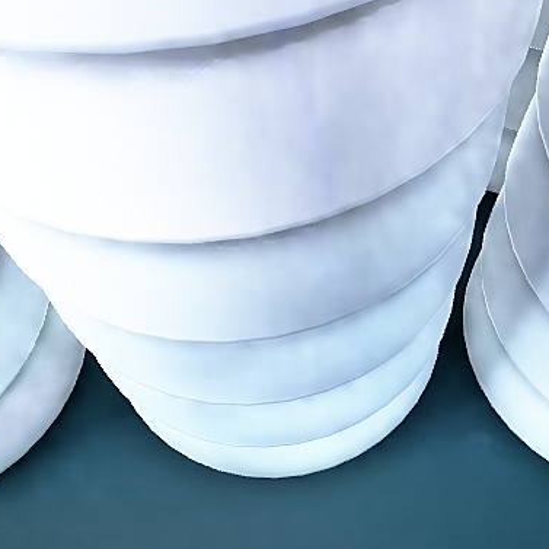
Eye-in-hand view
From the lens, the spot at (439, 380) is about 0.238 m away.
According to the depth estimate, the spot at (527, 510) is 0.215 m from the camera.
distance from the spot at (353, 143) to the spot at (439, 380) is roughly 0.162 m
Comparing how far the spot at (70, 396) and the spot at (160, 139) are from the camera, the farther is the spot at (70, 396).
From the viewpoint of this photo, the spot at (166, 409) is 0.187 m away.
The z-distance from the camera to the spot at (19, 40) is 0.072 m.
